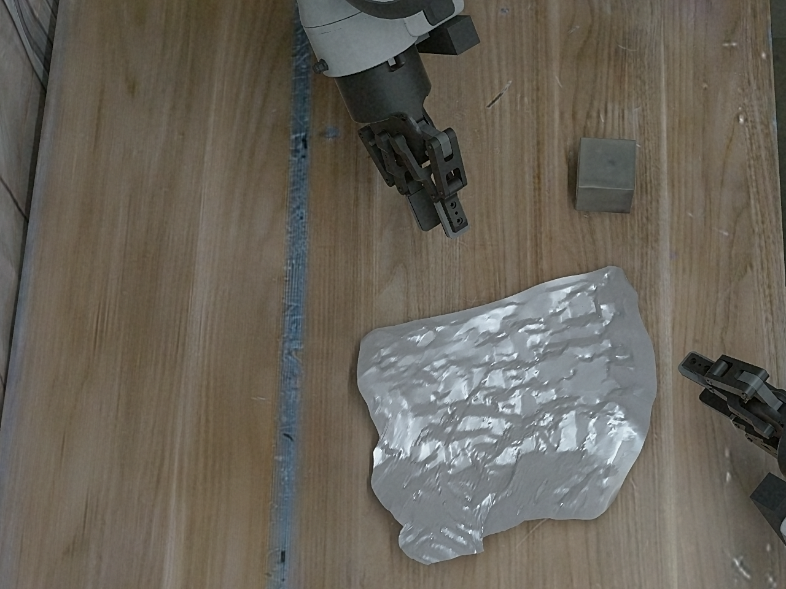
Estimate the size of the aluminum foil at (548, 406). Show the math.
Real span ≈ 26.5 cm
Opposite edges: (373, 455), (656, 377)
Span in the image = √((656 - 373)² + (455 - 377)²) = 294 px
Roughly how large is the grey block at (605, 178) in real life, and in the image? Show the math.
Real span ≈ 7.3 cm
Opposite edges: (604, 212), (608, 138)
Span in the image = √((608 - 604)² + (212 - 138)²) = 74 px
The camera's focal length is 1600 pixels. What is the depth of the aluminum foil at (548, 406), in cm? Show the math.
Distance = focal length × real span / span in the image = 1600 × 26.5 / 294 = 144.2 cm
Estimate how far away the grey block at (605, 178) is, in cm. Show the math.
Distance = focal length × real span / span in the image = 1600 × 7.3 / 74 = 157.8 cm
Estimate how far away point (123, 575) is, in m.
1.440
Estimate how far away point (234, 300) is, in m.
1.536
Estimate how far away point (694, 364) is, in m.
1.342
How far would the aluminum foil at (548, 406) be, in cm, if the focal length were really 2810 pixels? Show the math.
Distance = focal length × real span / span in the image = 2810 × 26.5 / 294 = 253.3 cm
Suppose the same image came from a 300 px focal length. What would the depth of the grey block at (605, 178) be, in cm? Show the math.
Distance = focal length × real span / span in the image = 300 × 7.3 / 74 = 29.6 cm
